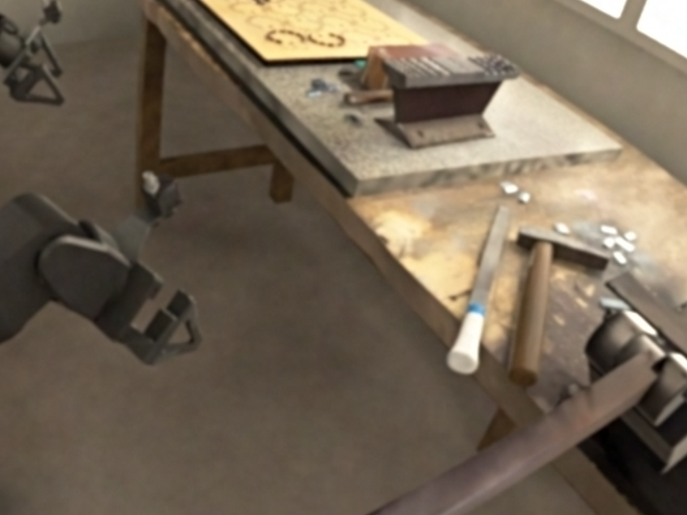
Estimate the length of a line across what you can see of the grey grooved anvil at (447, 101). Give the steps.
Physical size ≈ 13.6 cm
Edge pixels: (445, 57), (449, 144)
Size in pixels = √((449 - 445)² + (144 - 57)²) = 87 px
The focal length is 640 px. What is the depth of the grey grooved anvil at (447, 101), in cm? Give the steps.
Distance = focal length · physical size / size in pixels = 640 · 13.6 / 87 = 100.0 cm
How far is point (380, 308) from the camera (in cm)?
214.4
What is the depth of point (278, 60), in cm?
104.6
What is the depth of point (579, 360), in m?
0.70
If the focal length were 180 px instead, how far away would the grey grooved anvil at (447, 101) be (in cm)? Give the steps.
Distance = focal length · physical size / size in pixels = 180 · 13.6 / 87 = 28.1 cm
